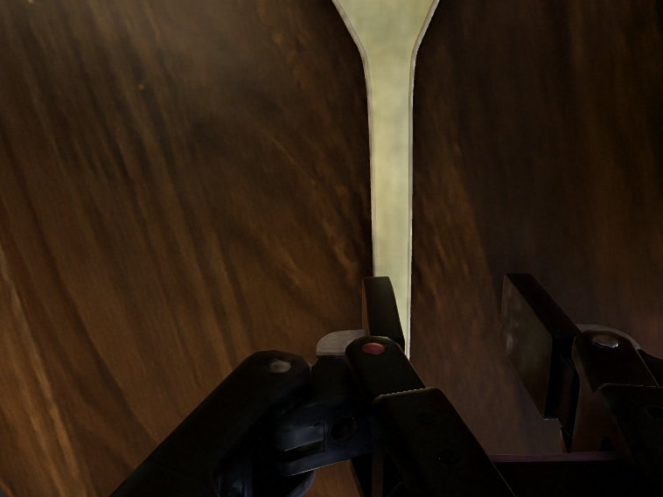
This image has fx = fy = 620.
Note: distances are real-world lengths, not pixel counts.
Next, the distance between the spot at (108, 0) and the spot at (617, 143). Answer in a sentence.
The distance from the spot at (108, 0) to the spot at (617, 143) is 0.153 m.
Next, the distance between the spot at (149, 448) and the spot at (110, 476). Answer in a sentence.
The distance from the spot at (149, 448) to the spot at (110, 476) is 0.016 m.
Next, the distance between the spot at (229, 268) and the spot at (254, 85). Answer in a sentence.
The distance from the spot at (229, 268) to the spot at (254, 85) is 0.054 m.
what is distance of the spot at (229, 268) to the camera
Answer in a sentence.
The z-distance from the camera to the spot at (229, 268) is 0.189 m.
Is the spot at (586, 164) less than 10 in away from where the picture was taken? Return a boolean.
true
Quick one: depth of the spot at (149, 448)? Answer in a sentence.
From where the picture was taken, the spot at (149, 448) is about 0.198 m away.
